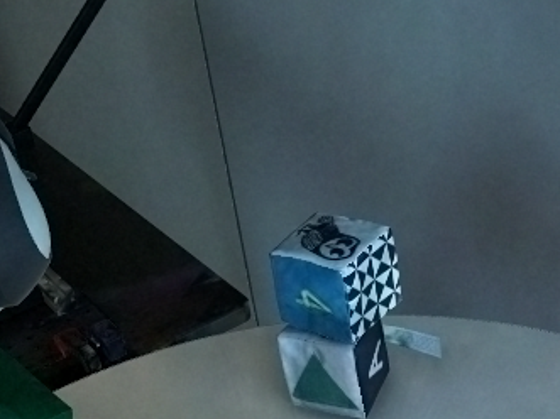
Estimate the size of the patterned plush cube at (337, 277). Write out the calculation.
Actual span ≈ 11.9 cm
Endpoints: (272, 266), (400, 289)
Span in the image = √((400 - 272)² + (289 - 266)²) = 130 px
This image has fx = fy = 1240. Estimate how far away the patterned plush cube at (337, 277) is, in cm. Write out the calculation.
Distance from the camera = focal length · actual span / span in the image = 1240 · 11.9 / 130 = 113.5 cm
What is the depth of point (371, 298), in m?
1.08
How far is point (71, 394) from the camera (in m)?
1.22
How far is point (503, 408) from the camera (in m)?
1.10
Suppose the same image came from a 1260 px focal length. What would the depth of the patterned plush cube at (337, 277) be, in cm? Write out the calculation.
Distance from the camera = focal length · actual span / span in the image = 1260 · 11.9 / 130 = 115.3 cm
